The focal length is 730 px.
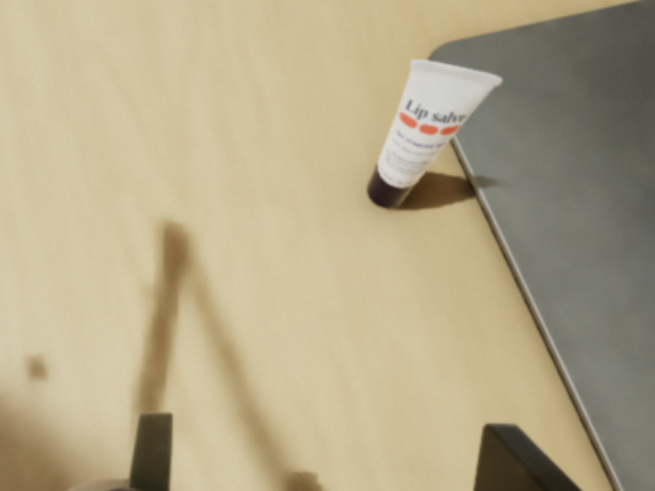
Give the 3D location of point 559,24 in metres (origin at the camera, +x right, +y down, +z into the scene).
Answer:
(0.104, -0.101, 0.366)

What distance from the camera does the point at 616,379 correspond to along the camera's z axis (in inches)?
11.64

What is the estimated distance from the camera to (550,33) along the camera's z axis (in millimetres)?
362

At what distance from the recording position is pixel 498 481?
0.156 m

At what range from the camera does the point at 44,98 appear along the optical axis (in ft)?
0.995

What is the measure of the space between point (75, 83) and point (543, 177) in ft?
0.671

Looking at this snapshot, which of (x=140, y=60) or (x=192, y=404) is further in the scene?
(x=140, y=60)

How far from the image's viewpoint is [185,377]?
0.266m

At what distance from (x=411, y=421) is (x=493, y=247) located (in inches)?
3.32

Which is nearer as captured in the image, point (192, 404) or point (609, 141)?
point (192, 404)

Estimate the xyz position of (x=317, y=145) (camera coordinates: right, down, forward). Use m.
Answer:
(-0.006, -0.042, 0.321)

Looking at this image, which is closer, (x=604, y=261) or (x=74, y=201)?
(x=74, y=201)

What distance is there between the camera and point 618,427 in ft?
0.943

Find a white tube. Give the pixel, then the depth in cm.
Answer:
[441,113], 25.8 cm

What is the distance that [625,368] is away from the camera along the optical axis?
0.298 m

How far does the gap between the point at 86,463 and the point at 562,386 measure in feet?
0.607

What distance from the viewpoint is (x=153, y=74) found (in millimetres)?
319
